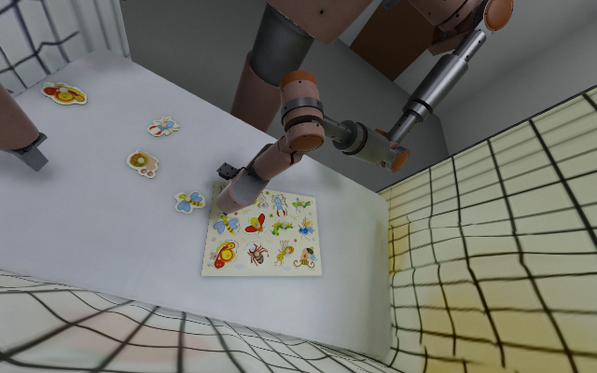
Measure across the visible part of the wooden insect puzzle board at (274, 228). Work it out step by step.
Physical span ≈ 29.7 cm
Edge pixels: (208, 228), (318, 228)
Span in the image = 318 − 208 = 110 px
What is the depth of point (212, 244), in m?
0.45
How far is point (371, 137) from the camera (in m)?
0.35
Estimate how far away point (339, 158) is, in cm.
193.6
